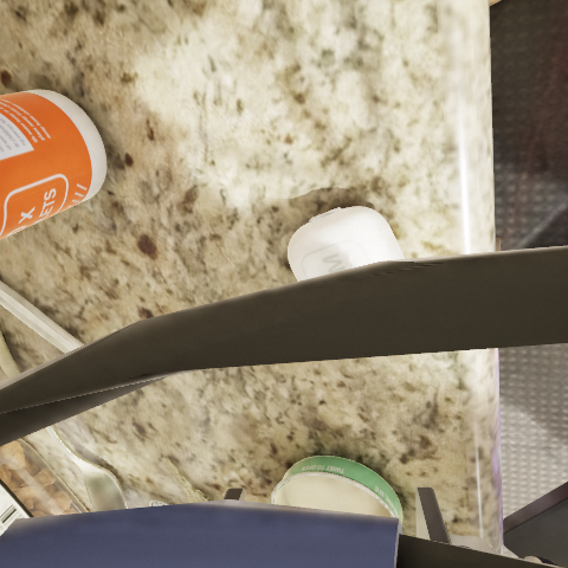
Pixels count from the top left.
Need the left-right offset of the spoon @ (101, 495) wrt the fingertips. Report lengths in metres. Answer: Approximately 0.159 metres left.
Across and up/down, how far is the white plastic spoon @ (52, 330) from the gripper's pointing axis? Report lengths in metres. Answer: The sideways and vertical offset from the gripper's axis to the white plastic spoon @ (52, 330) is 0.159 metres left and 0.045 metres up.
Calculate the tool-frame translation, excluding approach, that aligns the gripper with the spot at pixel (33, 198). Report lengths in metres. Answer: Aligning the claw with the spot at pixel (33, 198) in gripper coordinates takes 0.113 metres left and 0.114 metres up.
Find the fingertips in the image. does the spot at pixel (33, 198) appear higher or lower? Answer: The spot at pixel (33, 198) is higher in the image.
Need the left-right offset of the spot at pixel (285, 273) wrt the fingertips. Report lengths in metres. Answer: Approximately 0.022 metres left.
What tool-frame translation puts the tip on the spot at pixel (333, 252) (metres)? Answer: 0.000 metres right, 0.094 metres up and 0.012 metres forward, relative to the hand.
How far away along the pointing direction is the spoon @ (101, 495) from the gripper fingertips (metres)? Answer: Estimated 0.147 metres.
